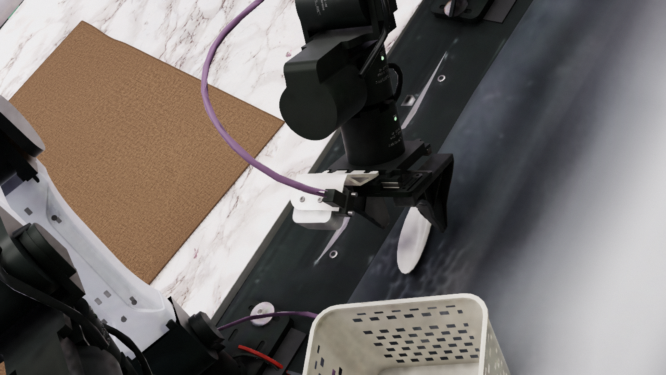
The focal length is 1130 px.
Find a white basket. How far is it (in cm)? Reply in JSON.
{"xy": [338, 341], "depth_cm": 106.0}
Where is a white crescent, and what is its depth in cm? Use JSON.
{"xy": [408, 257], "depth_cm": 115.2}
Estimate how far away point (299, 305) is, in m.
1.196
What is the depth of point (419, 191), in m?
1.043
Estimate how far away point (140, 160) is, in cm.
143.7
